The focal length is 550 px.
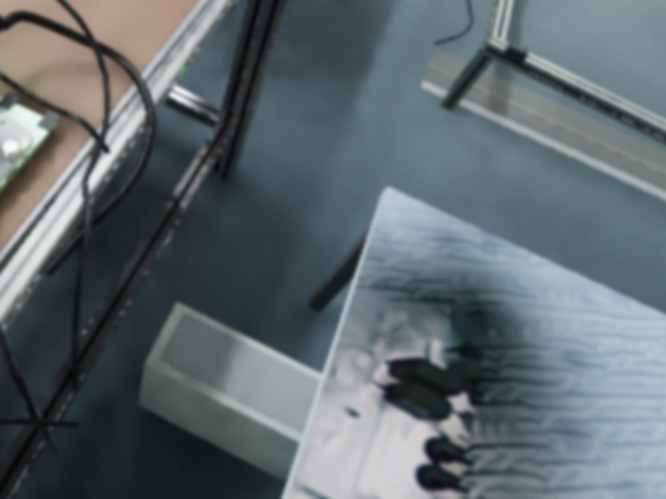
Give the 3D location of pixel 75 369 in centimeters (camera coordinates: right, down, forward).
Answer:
(-26.3, 12.0, 54.1)

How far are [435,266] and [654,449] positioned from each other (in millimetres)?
354

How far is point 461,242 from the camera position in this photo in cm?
91.1

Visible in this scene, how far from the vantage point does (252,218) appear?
1329 mm

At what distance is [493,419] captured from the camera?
0.80 m

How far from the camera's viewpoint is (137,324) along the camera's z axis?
3.724 ft

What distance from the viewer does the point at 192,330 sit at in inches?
32.55

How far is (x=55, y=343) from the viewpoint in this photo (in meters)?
1.06

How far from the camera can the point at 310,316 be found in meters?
1.28

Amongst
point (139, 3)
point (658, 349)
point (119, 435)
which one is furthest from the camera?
point (119, 435)

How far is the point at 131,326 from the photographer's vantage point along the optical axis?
1129 mm

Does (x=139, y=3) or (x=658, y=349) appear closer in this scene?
(x=139, y=3)

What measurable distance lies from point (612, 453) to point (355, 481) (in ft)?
1.18

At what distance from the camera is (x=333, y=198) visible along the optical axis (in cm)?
143.2

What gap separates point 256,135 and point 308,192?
212mm

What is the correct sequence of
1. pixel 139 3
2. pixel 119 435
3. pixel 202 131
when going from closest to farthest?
pixel 139 3
pixel 119 435
pixel 202 131

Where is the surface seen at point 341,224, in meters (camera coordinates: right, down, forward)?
(0.009, -0.071, 1.406)

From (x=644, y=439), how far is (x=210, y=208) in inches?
35.27

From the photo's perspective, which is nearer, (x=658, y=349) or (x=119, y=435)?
(x=658, y=349)

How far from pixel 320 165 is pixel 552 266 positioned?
681 mm

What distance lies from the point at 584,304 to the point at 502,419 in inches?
9.73

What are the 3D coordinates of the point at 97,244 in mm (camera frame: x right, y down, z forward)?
(-533, -11, 1170)
